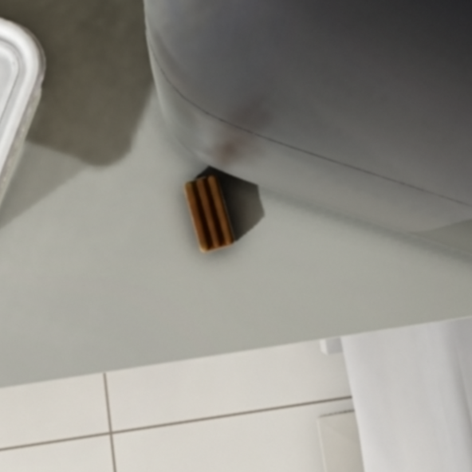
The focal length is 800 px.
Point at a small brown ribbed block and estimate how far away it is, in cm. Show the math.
Location: (209, 224)
Edges: (199, 178), (218, 248)
Span in the image = √((218 − 199)² + (248 − 178)²) = 73 px
Actual span ≈ 3.9 cm
Distance = focal length × actual span ÷ span in the image = 800 × 3.9 ÷ 73 = 42.7 cm
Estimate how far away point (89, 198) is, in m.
0.436
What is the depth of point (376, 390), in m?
1.158
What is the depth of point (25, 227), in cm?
43.2
